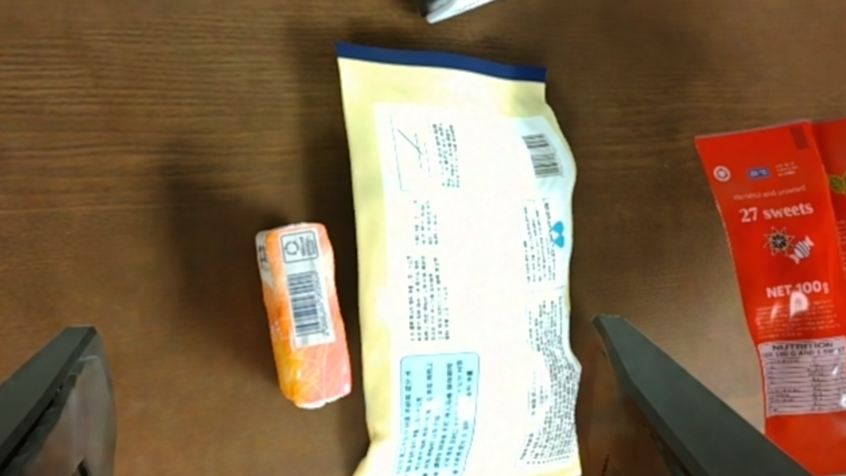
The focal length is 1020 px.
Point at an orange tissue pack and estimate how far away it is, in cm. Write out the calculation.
Pixel: (302, 326)
Endpoints: (290, 225), (319, 406)
Span in pixels = √((319 - 290)² + (406 - 225)²) = 183 px
Actual span ≈ 7.4 cm
Depth = focal length × actual span / span in pixels = 1020 × 7.4 / 183 = 41.2 cm
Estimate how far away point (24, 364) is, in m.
0.087
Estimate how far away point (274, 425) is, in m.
0.456
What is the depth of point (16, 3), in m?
0.423
